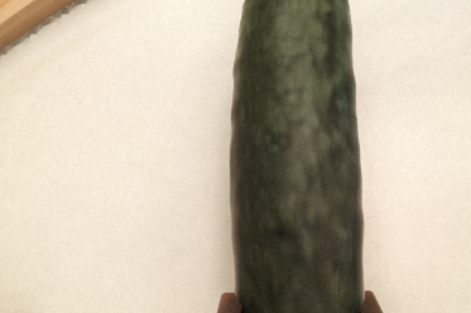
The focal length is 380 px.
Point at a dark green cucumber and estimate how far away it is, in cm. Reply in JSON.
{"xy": [312, 278], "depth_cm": 9.1}
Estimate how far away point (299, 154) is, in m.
0.095
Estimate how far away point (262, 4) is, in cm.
11.0
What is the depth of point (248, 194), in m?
0.099
